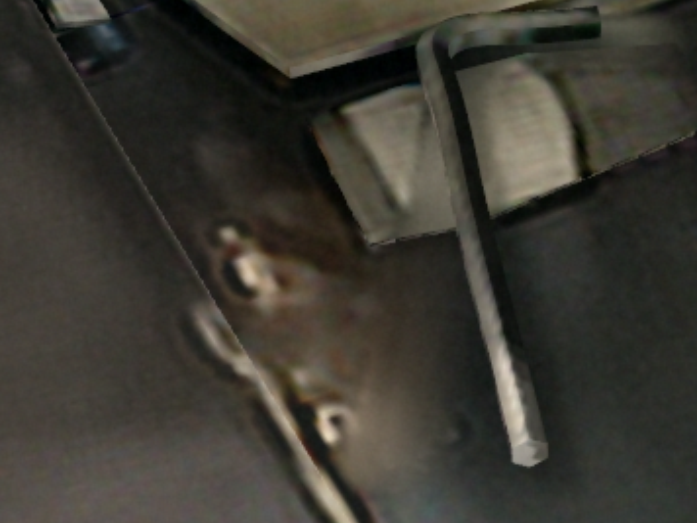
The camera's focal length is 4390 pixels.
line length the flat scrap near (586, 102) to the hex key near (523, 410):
64 millimetres
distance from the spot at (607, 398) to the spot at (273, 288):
49 millimetres
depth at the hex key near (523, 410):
553 millimetres
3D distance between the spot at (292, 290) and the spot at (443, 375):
26 millimetres
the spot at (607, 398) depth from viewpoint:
563 millimetres
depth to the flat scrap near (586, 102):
601 millimetres
